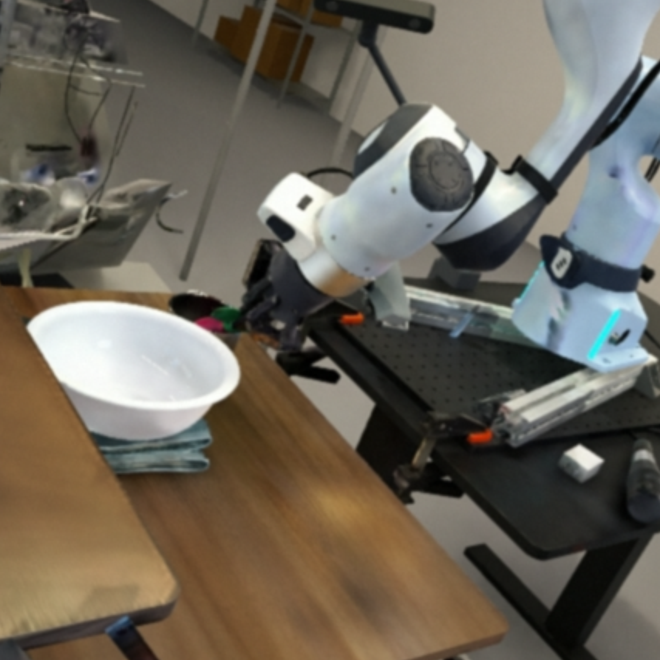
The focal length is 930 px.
Which is closer to the camera if you compare the black tapered cylinder seen at (642, 479) and pixel (405, 575)? Use a full sentence. In the depth comparison of the black tapered cylinder seen at (642, 479) and pixel (405, 575), the closer one is pixel (405, 575).
Measure how much further back pixel (538, 512) is relative to pixel (551, 5). Give it in cm. Tell me briefly. The range offset of pixel (538, 512) beyond pixel (551, 5) is 15.8 centimetres.
Out of the white charger seen at (571, 462) and pixel (602, 578), which one is the farther away? Use a full sentence. In terms of distance to the camera, between the white charger seen at (571, 462) and pixel (602, 578) the larger belongs to pixel (602, 578).
Along the viewing direction, how far away is pixel (241, 625)? Give it in cm. Tell me briefly. The photo places pixel (241, 625) at a depth of 75.5 centimetres.
How far is pixel (656, 496) from the white charger seen at (571, 462)? Give it in cm. Use a full sentence. Measured point to point, pixel (656, 496) and the white charger seen at (571, 462) are 10.6 centimetres apart.
Can you estimate how far pixel (538, 512) is from the black tapered cylinder seen at (642, 479)? Give it in cm. Use a full sentence. The real-world distance between the black tapered cylinder seen at (642, 479) and pixel (538, 512) is approximately 15.3 centimetres.
distance pixel (405, 575) and pixel (551, 5)
Give it in cm. Tell me briefly. The estimated distance from pixel (551, 5) to pixel (405, 575) is 55.1 centimetres.
